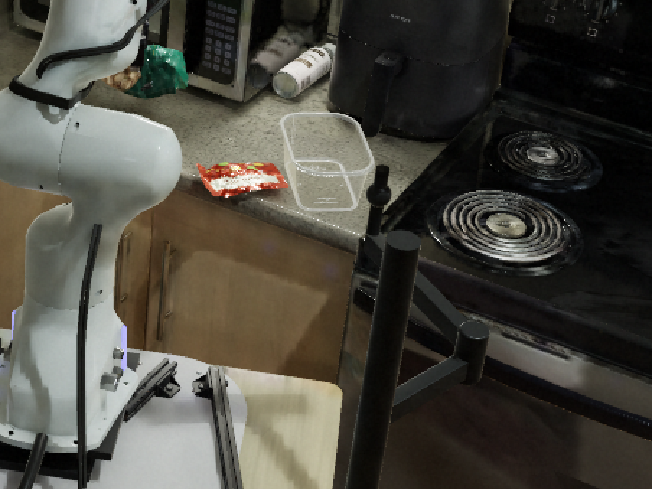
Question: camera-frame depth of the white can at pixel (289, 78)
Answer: 2.80 meters.

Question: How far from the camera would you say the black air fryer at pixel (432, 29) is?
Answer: 2.63 meters.

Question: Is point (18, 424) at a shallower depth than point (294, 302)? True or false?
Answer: True.

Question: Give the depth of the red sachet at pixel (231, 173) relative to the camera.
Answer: 2.55 meters.

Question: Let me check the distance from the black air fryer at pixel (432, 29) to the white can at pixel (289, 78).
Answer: 0.30 meters.

